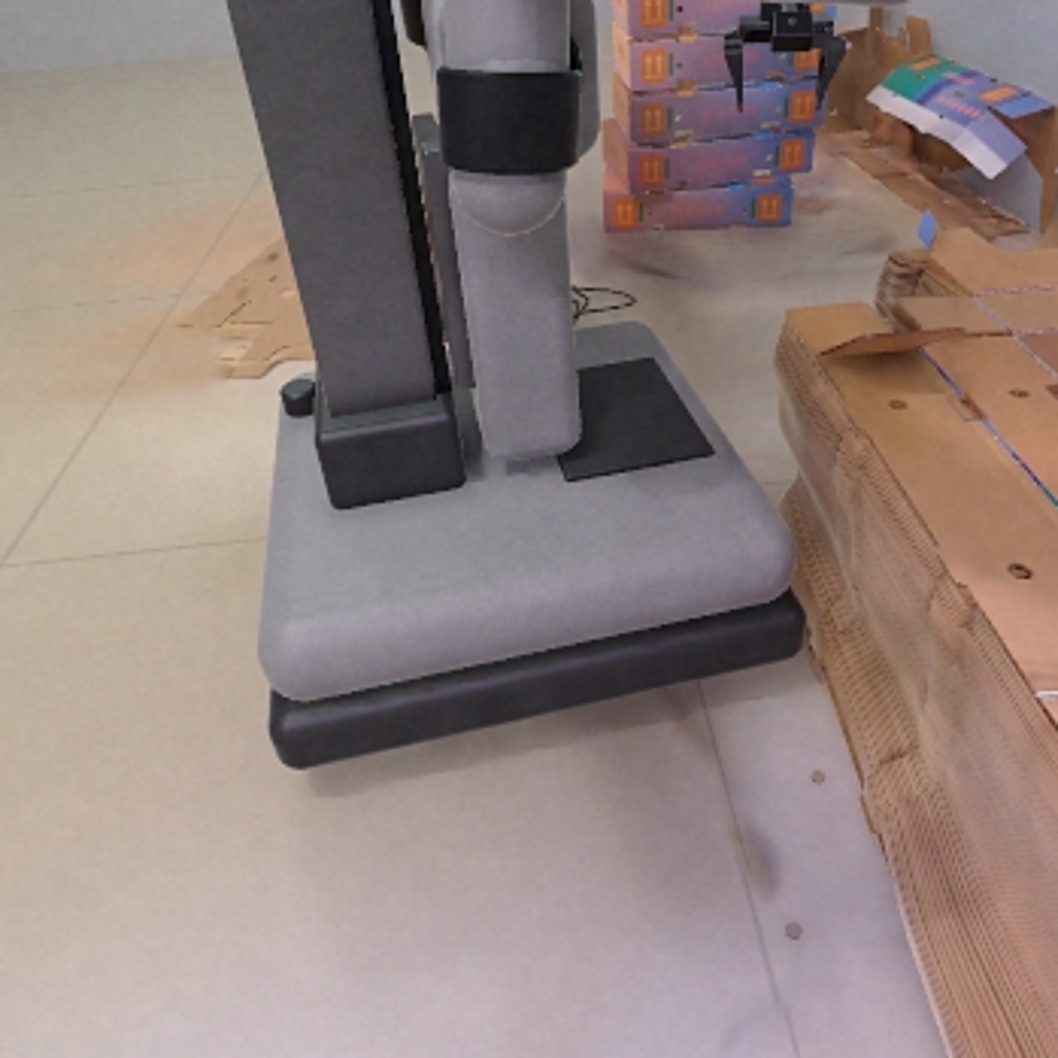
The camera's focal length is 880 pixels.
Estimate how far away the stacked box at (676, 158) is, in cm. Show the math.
Actual span ≈ 43.8 cm
Opposite edges: (603, 155), (812, 164)
Span in pixels = √((812 - 603)² + (164 - 155)²) = 209 px
Distance from the camera = focal length · actual span / span in pixels = 880 · 43.8 / 209 = 184.4 cm
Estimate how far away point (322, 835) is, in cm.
75.2
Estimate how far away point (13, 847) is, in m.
0.761
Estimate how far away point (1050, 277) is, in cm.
88.8
